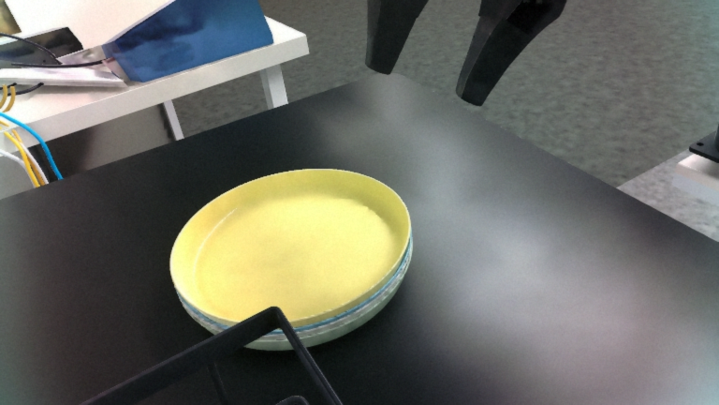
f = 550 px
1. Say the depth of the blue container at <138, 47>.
Looks like 80.4 centimetres.
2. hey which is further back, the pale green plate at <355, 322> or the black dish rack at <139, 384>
The pale green plate.
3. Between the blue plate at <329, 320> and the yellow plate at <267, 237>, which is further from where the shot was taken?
The yellow plate is the farther one.
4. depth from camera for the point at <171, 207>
I'd say 54.4 centimetres.
